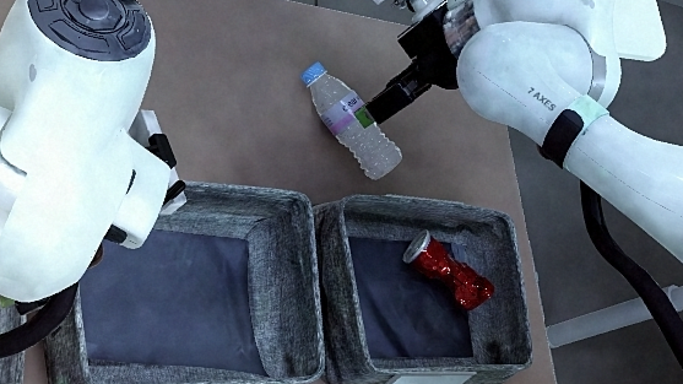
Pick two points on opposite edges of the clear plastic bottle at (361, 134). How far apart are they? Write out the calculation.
Physical size ≈ 15.3 cm
Endpoints: (316, 77), (389, 171)
Size in pixels = √((389 − 316)² + (171 − 77)²) = 119 px
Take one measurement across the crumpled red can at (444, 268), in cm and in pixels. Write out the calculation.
Physical size ≈ 12.1 cm
Endpoints: (412, 240), (483, 302)
Size in pixels = √((483 − 412)² + (302 − 240)²) = 94 px
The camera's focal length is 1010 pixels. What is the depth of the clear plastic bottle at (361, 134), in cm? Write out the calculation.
Depth = focal length × physical size / size in pixels = 1010 × 15.3 / 119 = 129.9 cm
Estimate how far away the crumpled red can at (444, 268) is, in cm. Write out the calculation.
Depth = focal length × physical size / size in pixels = 1010 × 12.1 / 94 = 130.0 cm
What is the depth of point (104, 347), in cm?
106.0
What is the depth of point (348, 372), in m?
1.163
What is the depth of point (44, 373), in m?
1.019
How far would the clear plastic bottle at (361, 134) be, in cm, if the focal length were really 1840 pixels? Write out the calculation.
Depth = focal length × physical size / size in pixels = 1840 × 15.3 / 119 = 236.6 cm
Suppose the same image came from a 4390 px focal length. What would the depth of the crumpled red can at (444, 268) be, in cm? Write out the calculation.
Depth = focal length × physical size / size in pixels = 4390 × 12.1 / 94 = 565.1 cm
